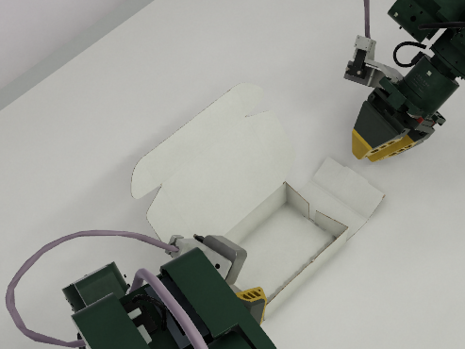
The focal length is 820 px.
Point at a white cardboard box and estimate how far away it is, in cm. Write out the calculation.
Location: (232, 148)
Opposite edges: (174, 132), (325, 262)
Span in pixels = √((325 - 174)² + (262 - 132)²) = 199 px
True span ≈ 23.3 cm
Distance = focal length · true span / span in pixels = 820 · 23.3 / 199 = 96.0 cm
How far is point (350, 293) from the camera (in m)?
0.980
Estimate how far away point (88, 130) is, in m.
1.133
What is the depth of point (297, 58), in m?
1.200
